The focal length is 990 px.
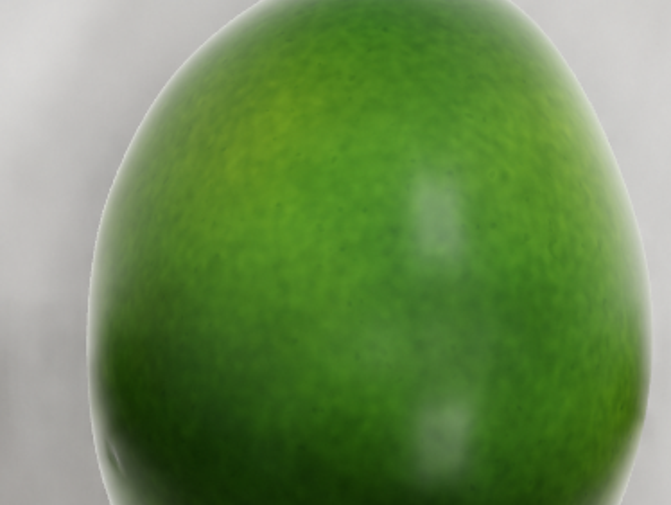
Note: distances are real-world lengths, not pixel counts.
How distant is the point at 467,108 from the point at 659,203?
0.071 m

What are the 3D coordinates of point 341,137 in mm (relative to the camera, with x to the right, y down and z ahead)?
(1, -11, 92)

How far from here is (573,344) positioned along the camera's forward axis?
0.092 metres

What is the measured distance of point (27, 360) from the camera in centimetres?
15.7

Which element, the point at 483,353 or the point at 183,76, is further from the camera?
the point at 183,76

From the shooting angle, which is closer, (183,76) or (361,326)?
(361,326)

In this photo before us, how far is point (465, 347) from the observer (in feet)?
0.284

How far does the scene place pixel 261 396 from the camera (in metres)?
0.087

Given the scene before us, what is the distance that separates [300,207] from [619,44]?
84mm

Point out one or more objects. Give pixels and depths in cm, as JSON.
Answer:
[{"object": "green lime", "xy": [429, 155], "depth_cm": 9.1}]

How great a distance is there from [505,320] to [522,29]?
0.036 meters

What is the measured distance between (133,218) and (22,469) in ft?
0.239

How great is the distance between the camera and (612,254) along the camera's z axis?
0.323ft

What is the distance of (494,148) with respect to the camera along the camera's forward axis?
0.305 ft

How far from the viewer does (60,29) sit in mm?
154

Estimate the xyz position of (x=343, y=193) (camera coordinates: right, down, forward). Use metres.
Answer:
(0.001, -0.005, 0.089)

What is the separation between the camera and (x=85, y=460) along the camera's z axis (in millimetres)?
157
